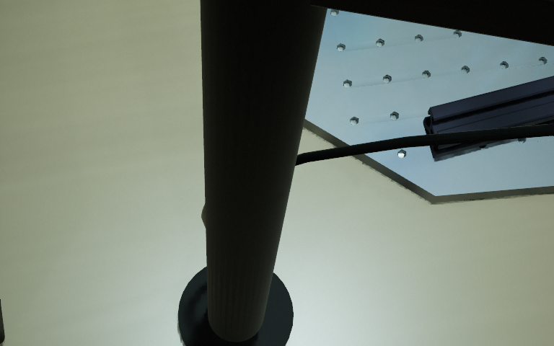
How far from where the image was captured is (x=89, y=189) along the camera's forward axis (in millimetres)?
643

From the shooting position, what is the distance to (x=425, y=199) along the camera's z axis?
25.68 inches

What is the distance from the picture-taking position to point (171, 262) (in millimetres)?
631

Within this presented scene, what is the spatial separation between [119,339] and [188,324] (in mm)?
41

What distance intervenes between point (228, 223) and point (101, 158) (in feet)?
0.878

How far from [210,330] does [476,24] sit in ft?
1.297

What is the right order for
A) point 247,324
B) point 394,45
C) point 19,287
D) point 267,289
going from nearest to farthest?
point 267,289, point 247,324, point 19,287, point 394,45

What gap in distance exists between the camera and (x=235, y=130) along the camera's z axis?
311 mm

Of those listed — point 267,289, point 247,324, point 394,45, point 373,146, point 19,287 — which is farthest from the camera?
point 394,45

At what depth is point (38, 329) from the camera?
61.3 cm

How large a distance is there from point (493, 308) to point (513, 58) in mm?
159

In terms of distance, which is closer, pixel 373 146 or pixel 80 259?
pixel 373 146

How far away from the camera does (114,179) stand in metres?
0.646

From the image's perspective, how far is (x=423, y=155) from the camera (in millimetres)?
649

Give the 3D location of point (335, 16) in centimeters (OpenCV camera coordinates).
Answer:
(3.7, -9.9, 67.7)

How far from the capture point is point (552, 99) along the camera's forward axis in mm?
647

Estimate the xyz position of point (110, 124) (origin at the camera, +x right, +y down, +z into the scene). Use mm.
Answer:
(-102, -30, 658)

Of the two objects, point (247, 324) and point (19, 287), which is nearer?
point (247, 324)

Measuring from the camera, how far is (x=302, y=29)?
25.5cm

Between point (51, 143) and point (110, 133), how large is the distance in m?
0.036

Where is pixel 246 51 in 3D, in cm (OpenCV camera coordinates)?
(-0.7, -3.0, 26.2)

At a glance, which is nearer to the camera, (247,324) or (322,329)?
(247,324)

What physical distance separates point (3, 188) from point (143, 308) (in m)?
0.112
